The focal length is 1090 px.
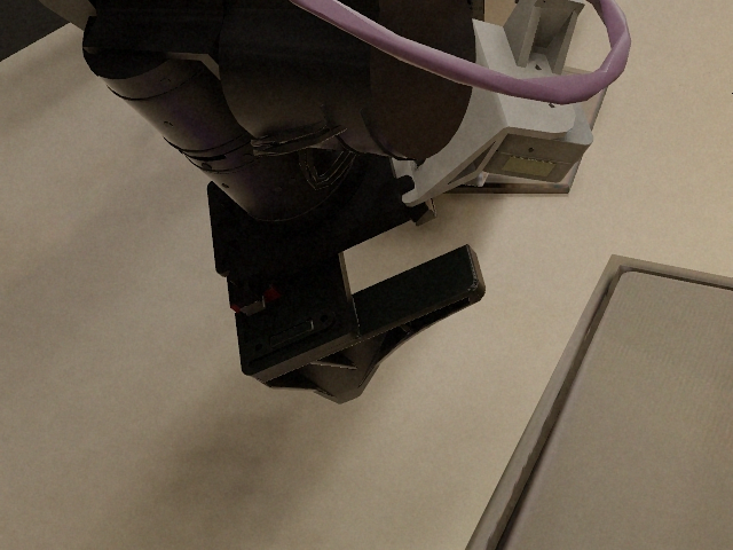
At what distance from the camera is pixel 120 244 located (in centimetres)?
75.0

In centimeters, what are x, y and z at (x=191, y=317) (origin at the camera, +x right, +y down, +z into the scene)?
(-10.8, 2.7, 67.5)

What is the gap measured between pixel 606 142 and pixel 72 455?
477mm

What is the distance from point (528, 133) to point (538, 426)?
9.04 inches

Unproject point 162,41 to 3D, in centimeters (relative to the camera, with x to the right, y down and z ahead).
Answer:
(-6.4, -7.3, 34.4)

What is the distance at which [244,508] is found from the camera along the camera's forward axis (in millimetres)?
539

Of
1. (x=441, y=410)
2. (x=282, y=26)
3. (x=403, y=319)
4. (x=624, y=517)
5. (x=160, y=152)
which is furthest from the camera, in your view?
(x=160, y=152)

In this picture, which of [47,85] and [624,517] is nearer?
[624,517]

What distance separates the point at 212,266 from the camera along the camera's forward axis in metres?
0.722

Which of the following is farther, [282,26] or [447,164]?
[447,164]

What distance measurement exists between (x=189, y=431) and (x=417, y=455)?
0.124m

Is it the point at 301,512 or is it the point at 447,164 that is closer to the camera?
the point at 447,164

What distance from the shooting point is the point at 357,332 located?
41.9cm

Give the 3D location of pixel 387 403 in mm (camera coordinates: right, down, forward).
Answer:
(12, 71, 600)

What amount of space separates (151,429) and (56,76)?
1.687 ft

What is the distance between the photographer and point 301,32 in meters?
0.315

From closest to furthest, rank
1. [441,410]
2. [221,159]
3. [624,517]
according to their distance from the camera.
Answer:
[221,159], [624,517], [441,410]

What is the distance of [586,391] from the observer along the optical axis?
59.5cm

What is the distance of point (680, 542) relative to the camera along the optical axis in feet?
1.653

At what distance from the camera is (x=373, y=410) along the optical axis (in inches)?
23.45

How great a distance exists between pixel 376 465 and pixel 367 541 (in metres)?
0.051

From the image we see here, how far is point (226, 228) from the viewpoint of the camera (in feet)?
1.495

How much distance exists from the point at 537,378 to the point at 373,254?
16.2cm
